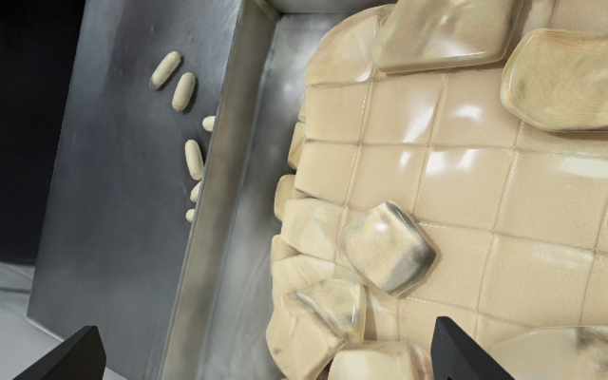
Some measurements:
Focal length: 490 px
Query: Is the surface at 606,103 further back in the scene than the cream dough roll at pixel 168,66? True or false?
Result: False.
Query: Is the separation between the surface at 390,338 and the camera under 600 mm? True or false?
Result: True.
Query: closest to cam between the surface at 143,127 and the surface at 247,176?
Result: surface at 247,176
